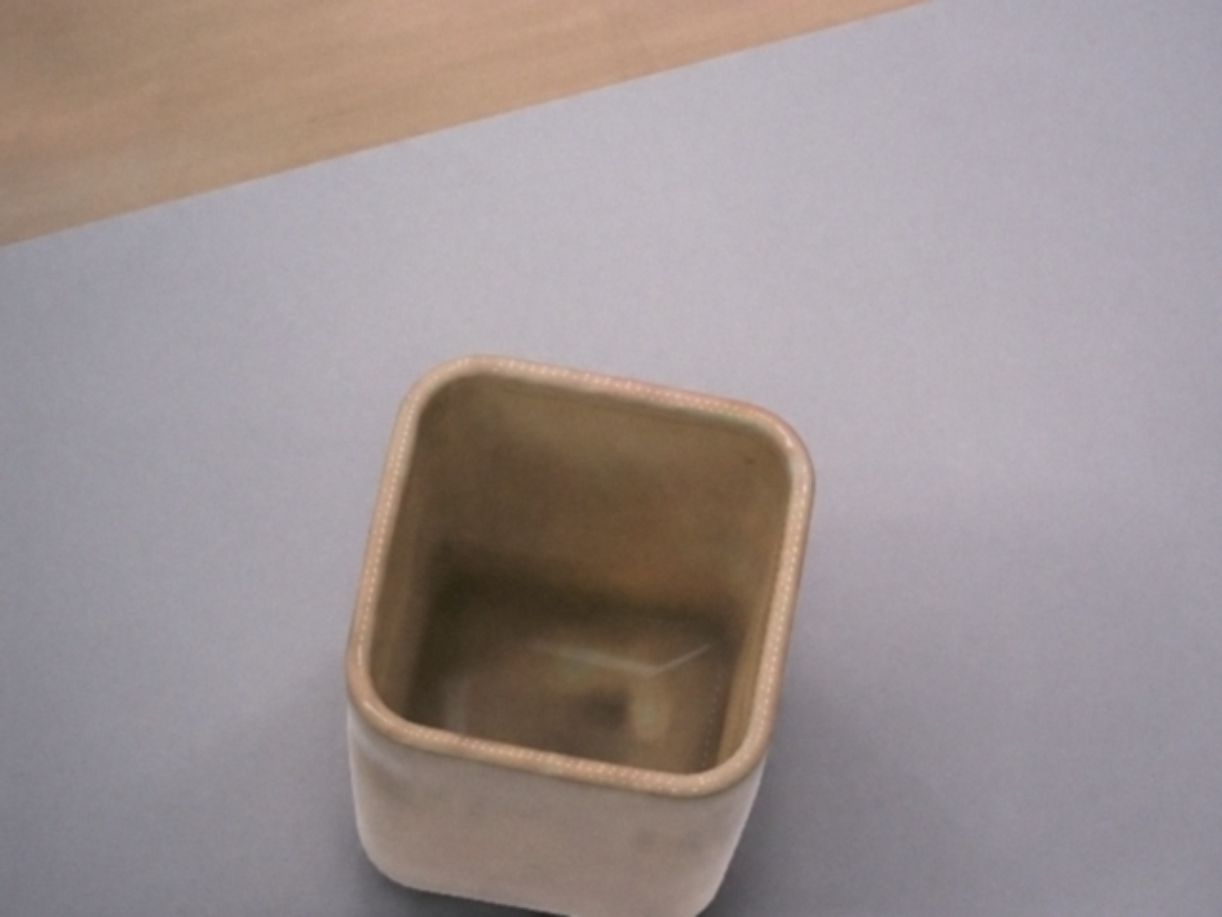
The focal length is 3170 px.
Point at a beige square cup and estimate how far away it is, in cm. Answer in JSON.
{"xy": [569, 667], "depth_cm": 69.1}
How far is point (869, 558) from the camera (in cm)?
71.3
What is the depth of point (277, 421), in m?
0.714
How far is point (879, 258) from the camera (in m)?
0.744
